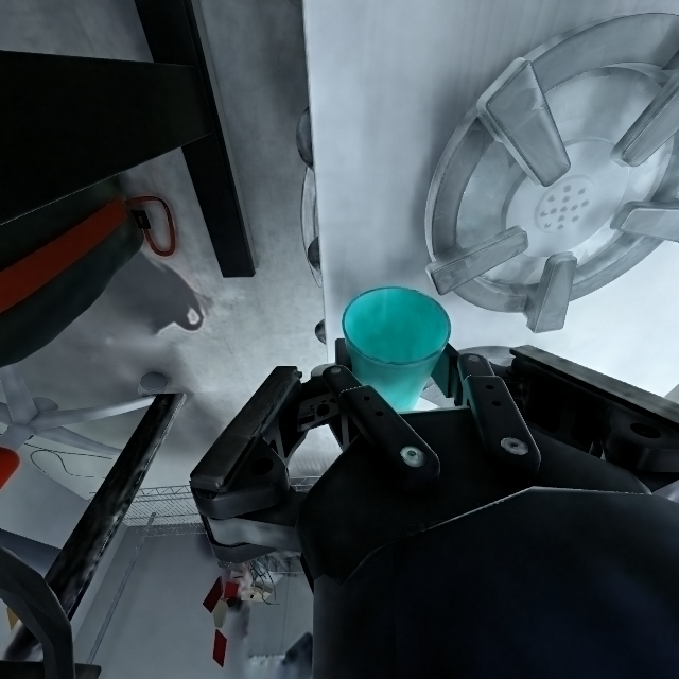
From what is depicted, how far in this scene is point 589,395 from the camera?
0.097m

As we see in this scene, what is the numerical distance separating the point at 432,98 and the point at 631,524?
15.8 centimetres

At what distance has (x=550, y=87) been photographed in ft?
0.387

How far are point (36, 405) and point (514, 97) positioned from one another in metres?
1.170

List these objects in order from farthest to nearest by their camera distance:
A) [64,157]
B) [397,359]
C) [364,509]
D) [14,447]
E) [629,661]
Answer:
[14,447] → [64,157] → [397,359] → [364,509] → [629,661]

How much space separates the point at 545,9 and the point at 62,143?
0.991 ft

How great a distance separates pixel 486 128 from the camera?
0.127 m

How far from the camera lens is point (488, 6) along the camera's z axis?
4.39 inches

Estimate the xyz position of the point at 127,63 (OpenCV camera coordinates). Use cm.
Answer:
(-20.6, -26.9, 28.8)

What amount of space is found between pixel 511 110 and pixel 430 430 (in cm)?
12.1

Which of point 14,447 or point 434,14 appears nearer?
point 434,14

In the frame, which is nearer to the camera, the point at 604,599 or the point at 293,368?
the point at 604,599

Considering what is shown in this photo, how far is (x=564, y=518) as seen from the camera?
0.036 meters

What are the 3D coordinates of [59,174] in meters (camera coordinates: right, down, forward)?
(-0.204, -0.120, 0.216)

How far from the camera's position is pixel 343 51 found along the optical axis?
119mm

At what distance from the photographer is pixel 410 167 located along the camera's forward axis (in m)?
0.146

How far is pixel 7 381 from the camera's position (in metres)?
0.711
